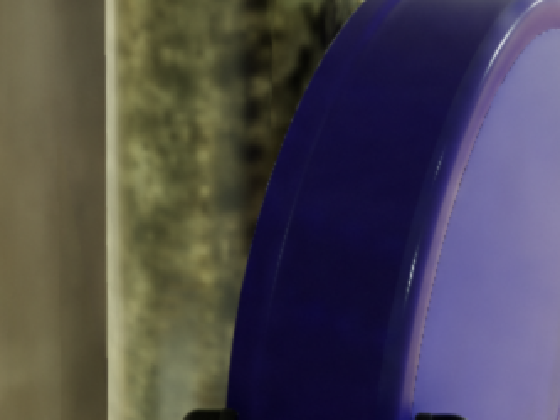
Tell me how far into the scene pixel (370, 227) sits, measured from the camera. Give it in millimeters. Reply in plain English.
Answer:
Seen from the camera, pixel (370, 227) lies at a depth of 145 millimeters.
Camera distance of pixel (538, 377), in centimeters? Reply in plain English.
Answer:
The depth of pixel (538, 377) is 21.1 centimeters.
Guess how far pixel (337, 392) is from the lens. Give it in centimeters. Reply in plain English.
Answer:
The camera sees pixel (337, 392) at a depth of 14.5 centimeters.
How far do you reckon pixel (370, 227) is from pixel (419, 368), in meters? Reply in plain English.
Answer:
Going straight from pixel (370, 227) to pixel (419, 368) covers 0.020 meters.
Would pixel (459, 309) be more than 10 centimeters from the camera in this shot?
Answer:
yep
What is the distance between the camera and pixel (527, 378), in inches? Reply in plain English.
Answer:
Pixel (527, 378) lies at roughly 8.0 inches from the camera.
